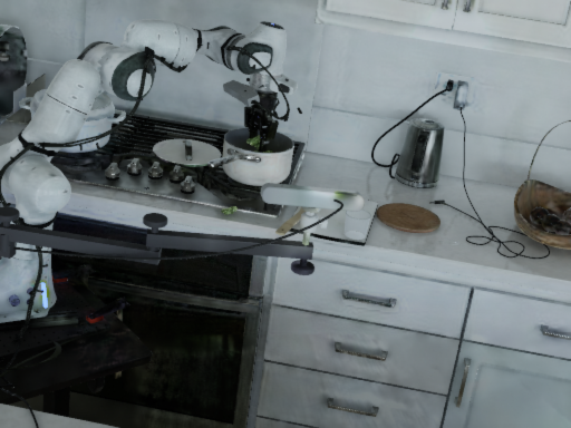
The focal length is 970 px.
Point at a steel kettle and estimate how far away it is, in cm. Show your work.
Location: (421, 144)
Edge pixels: (416, 182), (426, 119)
Size in the image = √((426 − 416)² + (182 − 119)²) = 64 px
Real size ≈ 19.7 cm
Depth = focal length × real size ÷ size in the image = 970 × 19.7 ÷ 64 = 298.6 cm
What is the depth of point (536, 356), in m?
2.66
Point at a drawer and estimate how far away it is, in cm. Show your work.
Location: (425, 308)
Edge pixels: (275, 276), (466, 312)
Size in the image = √((466 − 275)² + (312 − 276)²) = 194 px
Real size ≈ 52.8 cm
Depth = focal length × real size ÷ size in the image = 970 × 52.8 ÷ 194 = 264.0 cm
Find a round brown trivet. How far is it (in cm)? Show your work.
Location: (424, 219)
Edge pixels: (377, 212), (440, 223)
Size in the image = √((440 − 377)² + (223 − 212)²) = 64 px
Real size ≈ 18.1 cm
Depth = focal length × real size ÷ size in the image = 970 × 18.1 ÷ 64 = 274.3 cm
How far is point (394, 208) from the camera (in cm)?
281.3
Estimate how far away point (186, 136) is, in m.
3.16
